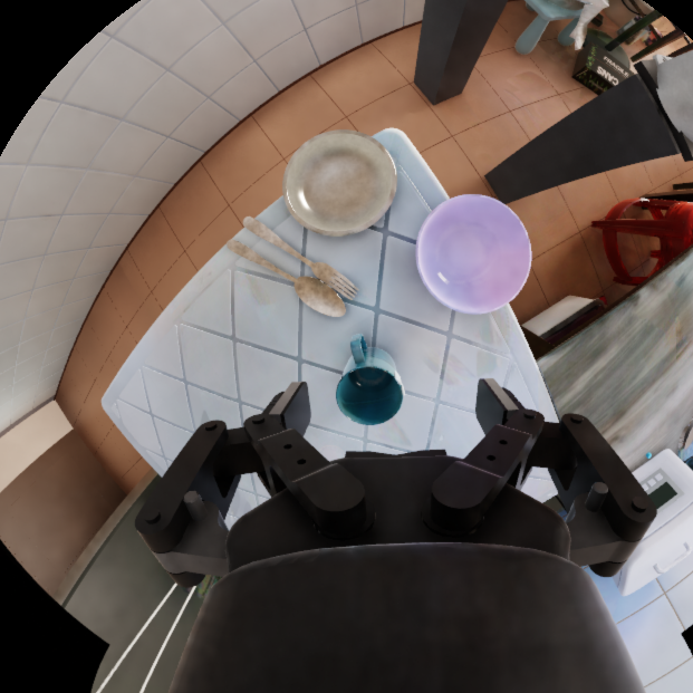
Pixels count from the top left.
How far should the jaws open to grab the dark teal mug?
78 mm.

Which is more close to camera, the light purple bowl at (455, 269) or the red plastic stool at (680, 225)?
The light purple bowl.

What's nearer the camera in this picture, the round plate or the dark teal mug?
The round plate.

